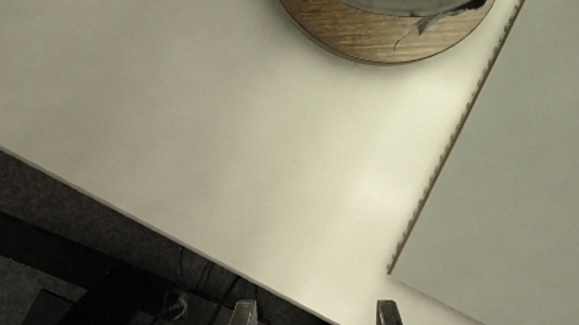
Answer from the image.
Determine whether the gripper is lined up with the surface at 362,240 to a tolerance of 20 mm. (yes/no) No
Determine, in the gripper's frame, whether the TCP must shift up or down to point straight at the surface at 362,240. Down
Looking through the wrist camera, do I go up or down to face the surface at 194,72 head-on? Up
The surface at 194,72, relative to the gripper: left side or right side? Left
